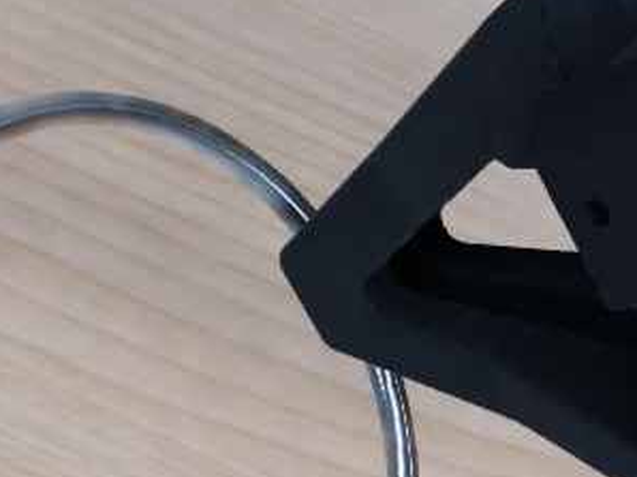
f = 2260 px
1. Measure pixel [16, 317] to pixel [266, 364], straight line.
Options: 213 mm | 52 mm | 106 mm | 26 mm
52 mm
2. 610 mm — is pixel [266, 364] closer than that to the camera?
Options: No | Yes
Yes
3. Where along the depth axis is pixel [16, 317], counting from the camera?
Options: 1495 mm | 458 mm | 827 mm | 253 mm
458 mm
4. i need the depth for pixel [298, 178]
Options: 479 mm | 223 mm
479 mm
